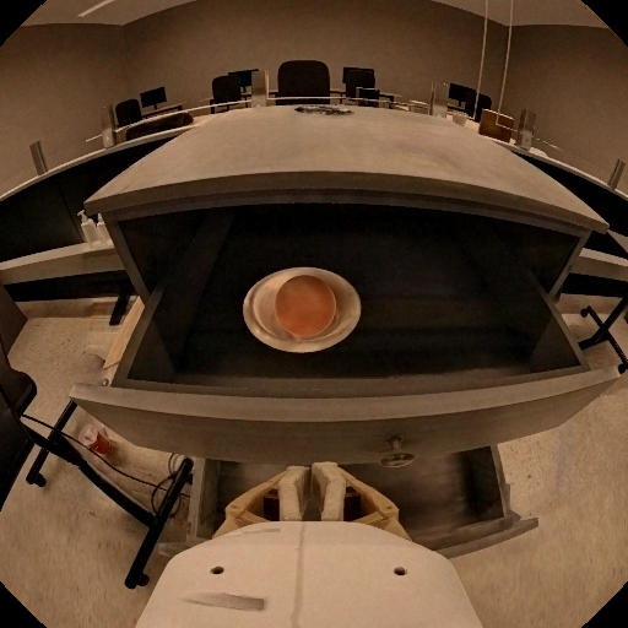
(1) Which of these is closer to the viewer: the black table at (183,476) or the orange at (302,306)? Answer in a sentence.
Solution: In the comparison between the black table at (183,476) and the orange at (302,306), the closer to the camera is the orange.
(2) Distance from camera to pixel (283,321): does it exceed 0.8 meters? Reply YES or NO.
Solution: NO
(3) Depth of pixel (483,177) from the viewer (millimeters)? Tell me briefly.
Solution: Pixel (483,177) appears at a camera distance of 228 millimeters.
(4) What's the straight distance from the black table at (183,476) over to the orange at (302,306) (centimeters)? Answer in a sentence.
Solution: The black table at (183,476) and the orange at (302,306) sit about 72.0 centimeters from each other.
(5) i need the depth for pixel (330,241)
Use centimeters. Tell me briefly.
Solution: The camera is separated from pixel (330,241) by 53.6 centimeters.
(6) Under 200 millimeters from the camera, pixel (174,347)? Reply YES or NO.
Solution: NO
